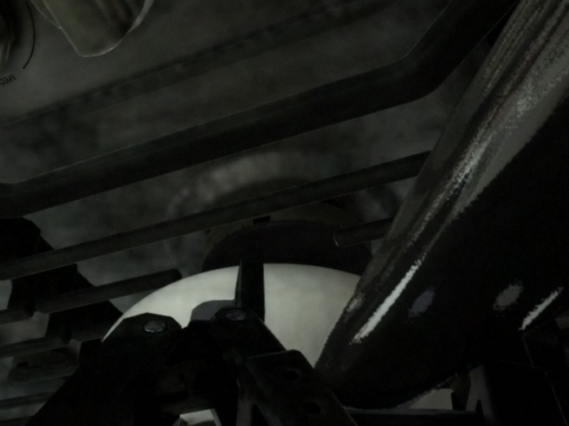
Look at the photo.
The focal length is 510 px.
- Camera-wise, the hob grate at (475, 4) or the spot at (483, 425), which is closer?
- The spot at (483, 425)
- Find the distance between the spot at (94, 92) and the camera.
- 21 centimeters
- By what amount is the spot at (105, 305) deeper than the spot at (439, 68)?
- 14 centimeters
